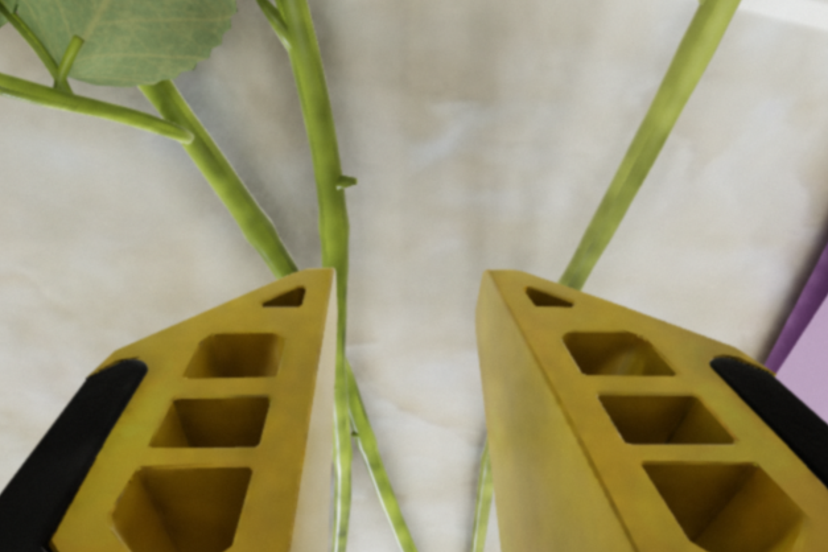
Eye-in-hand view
The surface at (x=736, y=119) is located 8 centimetres from the end effector's fingertips.
The surface at (x=779, y=338) is located 11 centimetres from the end effector's fingertips.
The surface at (x=350, y=276) is located 4 centimetres from the end effector's fingertips.
